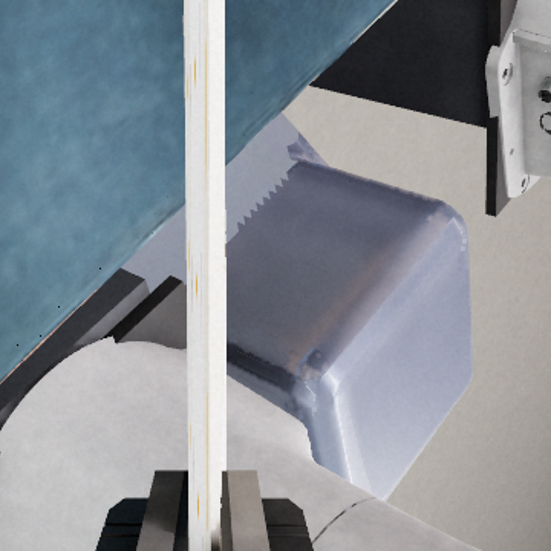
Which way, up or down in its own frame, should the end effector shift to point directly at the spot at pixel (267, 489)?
down
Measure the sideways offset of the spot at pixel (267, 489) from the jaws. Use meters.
0.02 to the right
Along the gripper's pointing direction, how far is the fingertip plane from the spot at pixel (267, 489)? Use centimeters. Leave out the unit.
20
